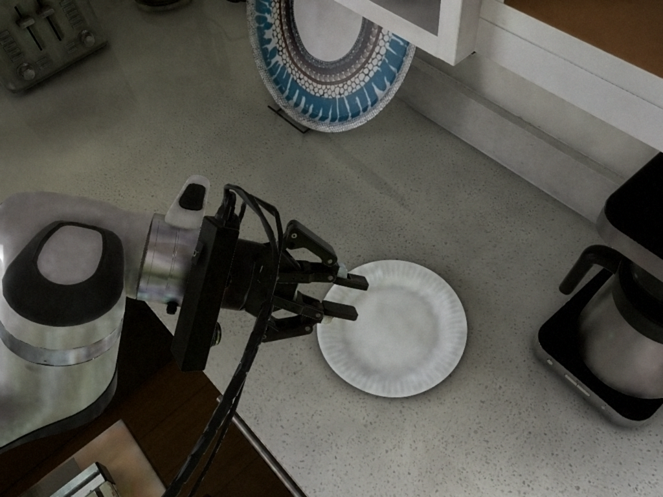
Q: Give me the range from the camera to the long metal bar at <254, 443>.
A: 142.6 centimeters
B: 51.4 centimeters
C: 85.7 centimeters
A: C
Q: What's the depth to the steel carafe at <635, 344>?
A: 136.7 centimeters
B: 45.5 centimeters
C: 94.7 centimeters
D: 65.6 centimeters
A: D
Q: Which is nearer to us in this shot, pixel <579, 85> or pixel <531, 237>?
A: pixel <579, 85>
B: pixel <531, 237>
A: A
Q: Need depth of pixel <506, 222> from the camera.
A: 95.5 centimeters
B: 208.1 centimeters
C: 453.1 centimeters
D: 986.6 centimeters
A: A
